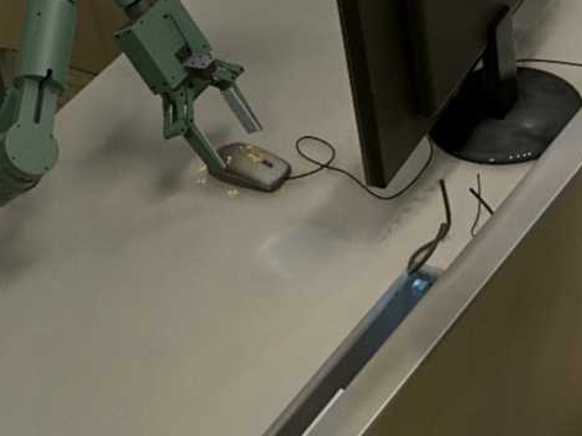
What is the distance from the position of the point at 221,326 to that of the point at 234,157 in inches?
11.35

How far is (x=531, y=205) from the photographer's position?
226.4 centimetres

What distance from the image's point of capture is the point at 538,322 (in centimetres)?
232.8

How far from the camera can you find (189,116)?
2733 millimetres

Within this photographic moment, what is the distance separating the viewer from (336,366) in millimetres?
2511

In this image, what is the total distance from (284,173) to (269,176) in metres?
0.02

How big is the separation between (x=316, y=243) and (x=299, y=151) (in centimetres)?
19.0

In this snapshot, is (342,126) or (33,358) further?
(342,126)

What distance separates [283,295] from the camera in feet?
8.58

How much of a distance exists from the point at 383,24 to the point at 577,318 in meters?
0.41

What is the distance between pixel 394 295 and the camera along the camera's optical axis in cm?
259.0

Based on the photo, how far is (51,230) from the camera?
9.114 feet

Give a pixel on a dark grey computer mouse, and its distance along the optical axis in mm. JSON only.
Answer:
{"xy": [241, 162], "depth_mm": 2780}

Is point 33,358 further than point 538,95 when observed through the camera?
No

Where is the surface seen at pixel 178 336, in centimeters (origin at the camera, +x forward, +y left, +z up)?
(258.4, 13.4, -14.1)

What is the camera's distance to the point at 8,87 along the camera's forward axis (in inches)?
119.02

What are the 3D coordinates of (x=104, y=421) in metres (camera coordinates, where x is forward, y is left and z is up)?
(2.485, 0.214, -0.233)
